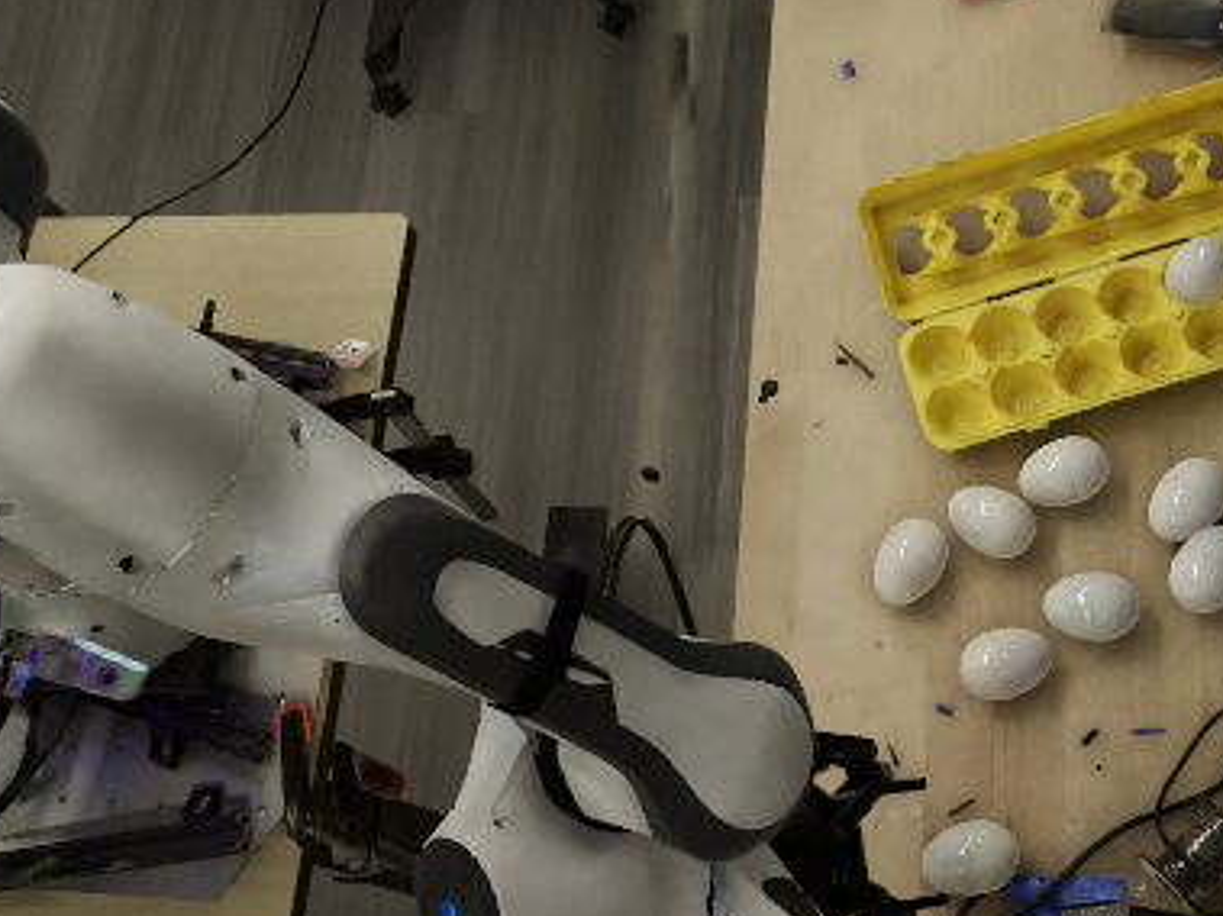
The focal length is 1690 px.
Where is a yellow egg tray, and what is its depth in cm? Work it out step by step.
Pixel: (1089, 359)
Opposite edges: (1053, 129), (1135, 395)
Span in the image = sqrt((1135 - 1053)**2 + (395 - 129)**2) = 278 px
True span ~ 20.6 cm
Depth = focal length * true span / span in the image = 1690 * 20.6 / 278 = 125.2 cm
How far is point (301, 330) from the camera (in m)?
1.387
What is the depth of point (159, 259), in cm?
143.9
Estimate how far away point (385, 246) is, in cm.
140.5
